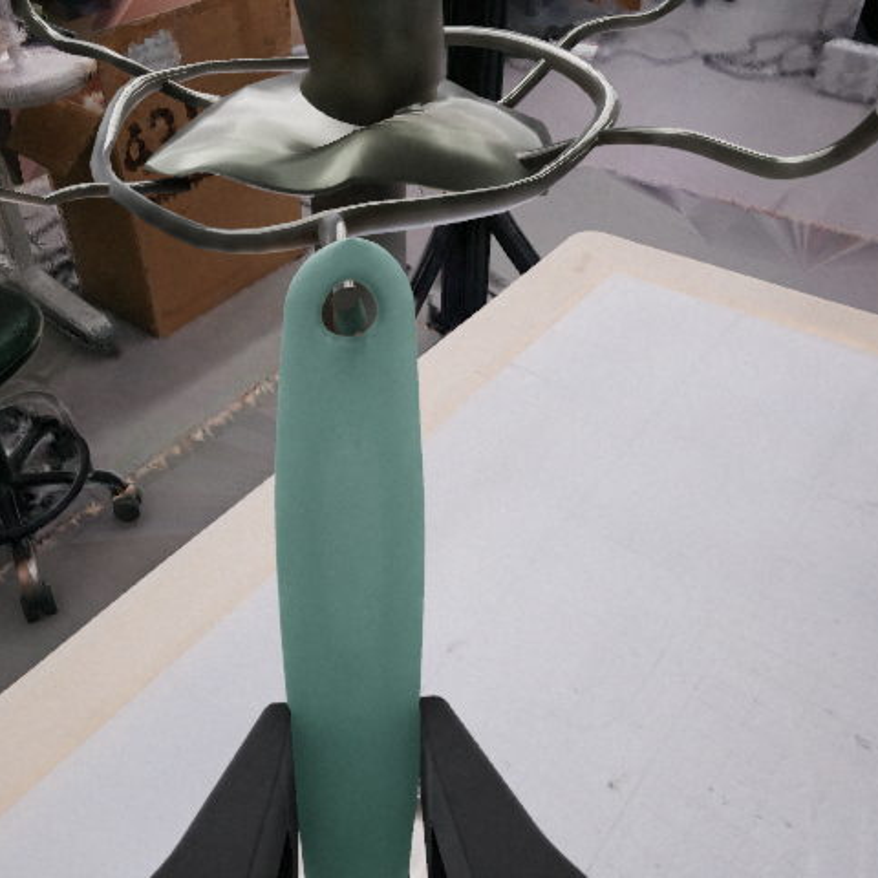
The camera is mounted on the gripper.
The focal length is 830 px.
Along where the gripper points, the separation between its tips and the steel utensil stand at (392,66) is 6.3 cm.
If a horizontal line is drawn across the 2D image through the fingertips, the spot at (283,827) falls below it.
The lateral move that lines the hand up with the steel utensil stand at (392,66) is 0.7 cm right.
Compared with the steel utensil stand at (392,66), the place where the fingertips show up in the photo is lower.
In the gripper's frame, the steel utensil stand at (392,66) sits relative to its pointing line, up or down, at 7.7 cm up.
